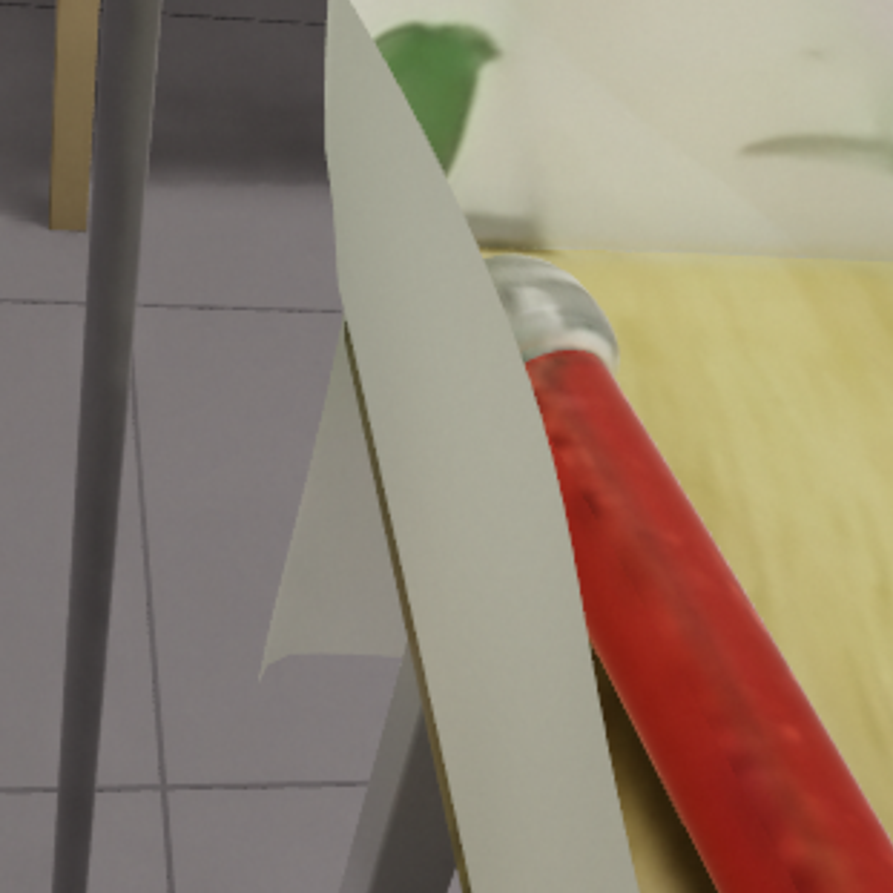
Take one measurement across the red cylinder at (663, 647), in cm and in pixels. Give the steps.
True size ~ 3.9 cm
Edges: (609, 676), (751, 603)
Apparent size = sqrt((751 - 609)**2 + (676 - 603)**2) = 160 px
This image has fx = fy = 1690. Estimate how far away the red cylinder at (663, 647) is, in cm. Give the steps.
Distance = focal length * true size / apparent size = 1690 * 3.9 / 160 = 41.2 cm
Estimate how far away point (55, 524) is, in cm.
149.4
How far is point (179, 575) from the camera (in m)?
1.470
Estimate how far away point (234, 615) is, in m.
1.446
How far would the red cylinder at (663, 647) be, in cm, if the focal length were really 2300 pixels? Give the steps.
Distance = focal length * true size / apparent size = 2300 * 3.9 / 160 = 56.1 cm
